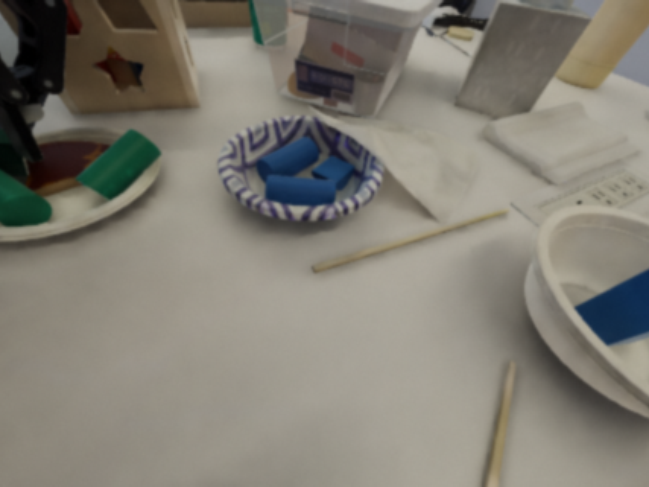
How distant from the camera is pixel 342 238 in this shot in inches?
9.08

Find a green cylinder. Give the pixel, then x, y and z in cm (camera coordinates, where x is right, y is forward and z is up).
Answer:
[2,203], at (-22.5, 19.1, 2.8)

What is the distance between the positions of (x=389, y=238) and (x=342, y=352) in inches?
4.36

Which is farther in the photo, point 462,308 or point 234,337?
point 462,308

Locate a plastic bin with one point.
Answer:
(350, 57)

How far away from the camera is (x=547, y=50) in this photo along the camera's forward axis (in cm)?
32.8

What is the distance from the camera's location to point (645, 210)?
28.1 centimetres

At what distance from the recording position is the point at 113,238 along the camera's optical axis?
21.6 centimetres

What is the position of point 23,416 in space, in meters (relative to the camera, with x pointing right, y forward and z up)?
(-0.158, 0.143, -0.091)

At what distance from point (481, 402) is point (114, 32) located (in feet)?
1.509

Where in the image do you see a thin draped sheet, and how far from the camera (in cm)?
[418,166], 25.9 cm

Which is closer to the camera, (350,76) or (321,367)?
(321,367)

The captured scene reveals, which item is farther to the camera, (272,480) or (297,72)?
(297,72)

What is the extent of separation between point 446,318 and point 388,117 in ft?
1.001

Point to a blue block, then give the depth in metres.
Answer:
[622, 303], 0.158 metres

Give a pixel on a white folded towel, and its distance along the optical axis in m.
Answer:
(558, 154), 0.323 m

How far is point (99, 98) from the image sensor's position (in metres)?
0.313

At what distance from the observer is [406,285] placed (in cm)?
20.5

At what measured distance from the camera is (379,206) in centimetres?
25.9

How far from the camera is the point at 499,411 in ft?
0.497

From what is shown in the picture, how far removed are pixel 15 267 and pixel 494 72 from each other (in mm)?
568

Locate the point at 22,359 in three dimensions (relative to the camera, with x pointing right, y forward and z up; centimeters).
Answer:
(-17.6, 15.9, -6.8)
